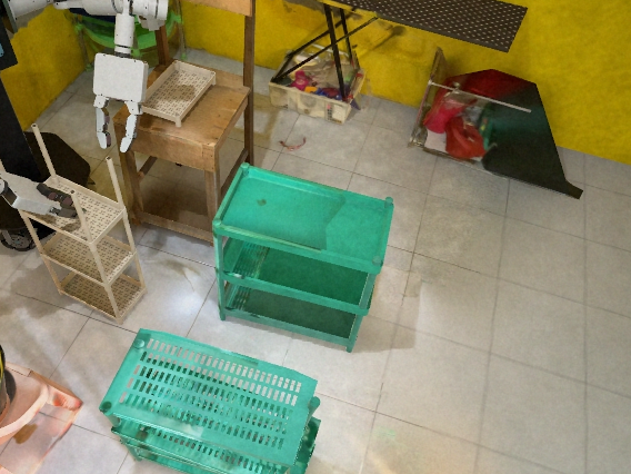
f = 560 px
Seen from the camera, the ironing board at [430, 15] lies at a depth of 2.6m.
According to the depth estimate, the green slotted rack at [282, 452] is 1.5m from the camera.
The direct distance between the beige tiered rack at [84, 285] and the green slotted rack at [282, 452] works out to 1.3m.
